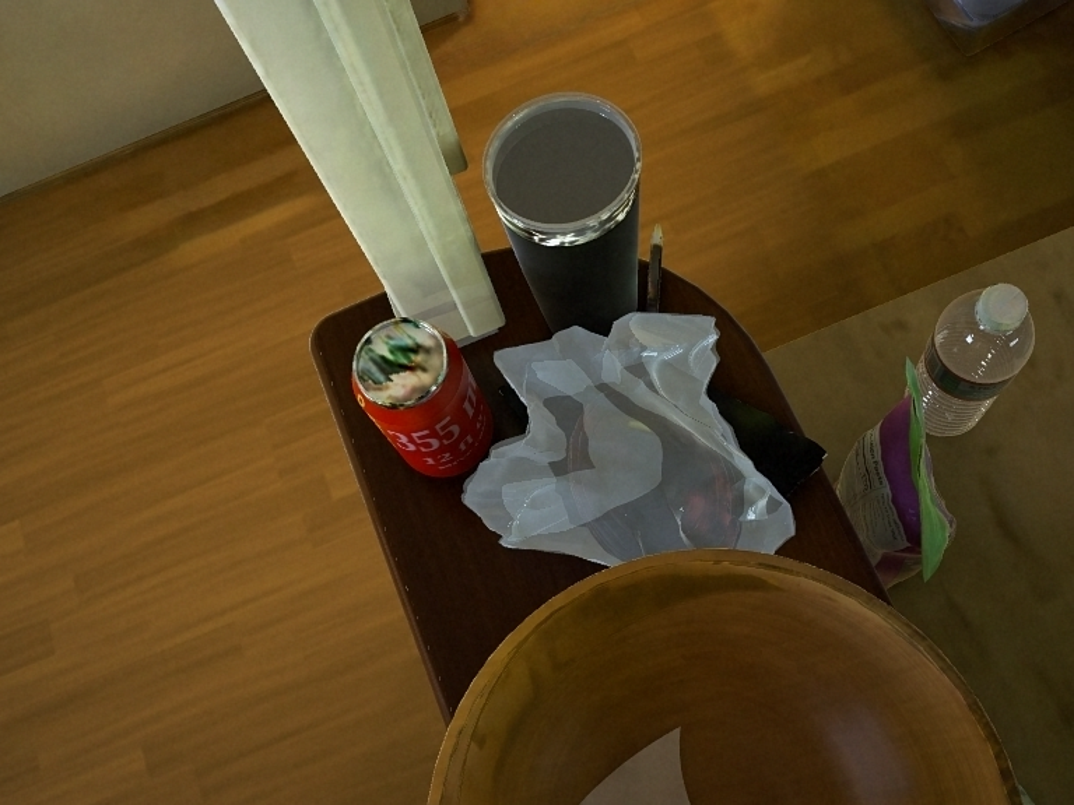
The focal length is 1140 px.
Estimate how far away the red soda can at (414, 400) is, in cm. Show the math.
Physical size ~ 6.3 cm
Edges: (374, 422), (469, 371)
Apparent size = sqrt((469 - 374)**2 + (422 - 371)**2) = 108 px
Distance from the camera = focal length * physical size / apparent size = 1140 * 6.3 / 108 = 66.5 cm
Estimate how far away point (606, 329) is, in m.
0.75
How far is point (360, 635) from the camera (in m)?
1.80
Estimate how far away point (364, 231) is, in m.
0.61
